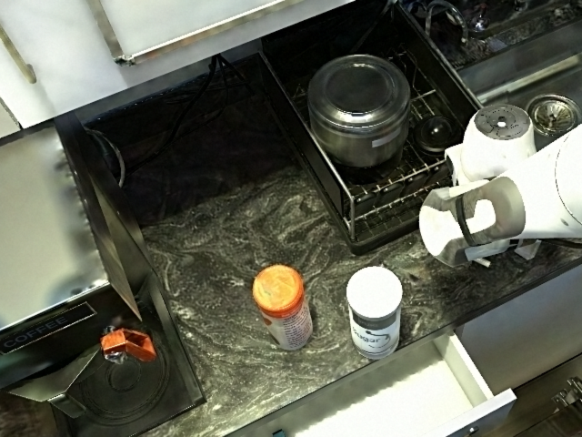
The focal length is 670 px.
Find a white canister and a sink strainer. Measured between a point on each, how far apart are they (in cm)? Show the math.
White canister: pixel (380, 345), depth ~ 102.9 cm
Sink strainer: pixel (549, 114), depth ~ 152.0 cm
Gap in the image plane ~ 59.3 cm
Depth gap = 152.0 - 102.9 = 49.1 cm
Total distance = sqrt(gap in the image plane**2 + depth gap**2) = sqrt(59.3**2 + 49.1**2) = 77.0 cm
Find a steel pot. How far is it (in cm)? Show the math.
Location: (361, 116)
Edge pixels: (358, 53), (358, 184)
Size in pixels = 184 - 53 = 131 px
Physical size ~ 21.9 cm
Distance = focal length * physical size / size in pixels = 670 * 21.9 / 131 = 112.0 cm
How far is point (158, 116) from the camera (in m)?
1.30
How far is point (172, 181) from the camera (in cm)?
127.9
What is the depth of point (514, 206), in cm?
65.4
